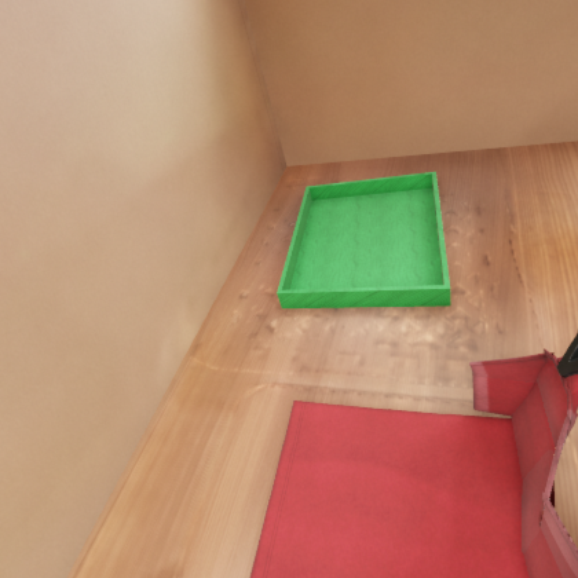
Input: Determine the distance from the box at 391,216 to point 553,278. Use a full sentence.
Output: Taking depth into account, the box at 391,216 and point 553,278 are 309 millimeters apart.
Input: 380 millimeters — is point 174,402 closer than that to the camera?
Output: No
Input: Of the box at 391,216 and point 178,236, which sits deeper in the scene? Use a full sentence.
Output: Between the box at 391,216 and point 178,236, the greater distance from the camera belongs to the box at 391,216.
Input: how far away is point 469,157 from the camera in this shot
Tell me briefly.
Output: Point 469,157 lies at roughly 1033 millimeters from the camera.
